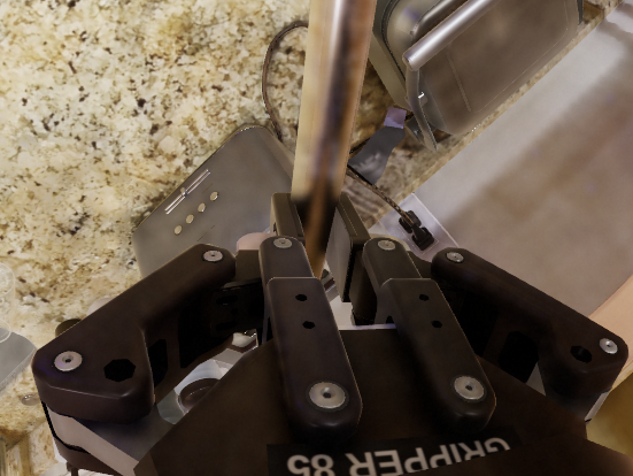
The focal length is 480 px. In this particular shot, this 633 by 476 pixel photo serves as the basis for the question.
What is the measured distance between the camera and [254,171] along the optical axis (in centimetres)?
56.4

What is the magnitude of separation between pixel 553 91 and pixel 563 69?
0.048 metres

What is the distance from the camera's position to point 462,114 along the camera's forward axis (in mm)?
589

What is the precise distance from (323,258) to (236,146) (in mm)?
459

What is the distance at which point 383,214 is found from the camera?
2.410 feet

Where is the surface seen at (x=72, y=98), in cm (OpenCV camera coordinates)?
(-27.6, -16.2, 48.9)

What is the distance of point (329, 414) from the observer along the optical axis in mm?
70

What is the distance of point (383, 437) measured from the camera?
0.075 meters

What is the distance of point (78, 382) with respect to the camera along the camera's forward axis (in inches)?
2.87

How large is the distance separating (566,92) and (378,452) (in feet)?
2.451

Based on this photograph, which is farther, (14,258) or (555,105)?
(555,105)

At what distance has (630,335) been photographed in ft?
0.849

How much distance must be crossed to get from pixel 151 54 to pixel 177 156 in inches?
6.06

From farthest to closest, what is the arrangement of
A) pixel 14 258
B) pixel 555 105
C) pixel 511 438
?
pixel 555 105 > pixel 14 258 > pixel 511 438

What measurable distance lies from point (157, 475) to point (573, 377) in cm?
8.4

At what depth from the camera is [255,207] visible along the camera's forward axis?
0.540m

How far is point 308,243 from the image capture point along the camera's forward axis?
0.162 metres

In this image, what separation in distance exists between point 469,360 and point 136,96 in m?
0.539

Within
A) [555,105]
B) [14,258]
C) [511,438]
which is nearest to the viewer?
[511,438]

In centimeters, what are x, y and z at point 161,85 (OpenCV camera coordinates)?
(-18.1, -18.2, 53.5)

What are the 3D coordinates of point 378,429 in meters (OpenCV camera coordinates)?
(0.011, 0.032, 0.077)

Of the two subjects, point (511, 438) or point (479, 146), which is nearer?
point (511, 438)
